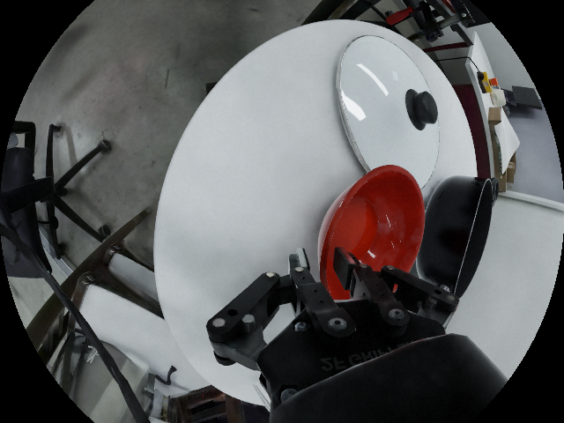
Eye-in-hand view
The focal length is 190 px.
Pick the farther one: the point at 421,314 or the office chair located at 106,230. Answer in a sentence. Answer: The farther one is the office chair located at 106,230.
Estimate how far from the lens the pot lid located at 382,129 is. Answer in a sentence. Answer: It's 18.5 cm away.
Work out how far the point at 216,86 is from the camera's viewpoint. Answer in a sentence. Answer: It's 14.2 cm away.
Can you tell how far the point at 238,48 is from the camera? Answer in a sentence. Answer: The point at 238,48 sits about 74.0 cm away.
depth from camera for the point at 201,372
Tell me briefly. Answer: 19.3 cm, roughly.
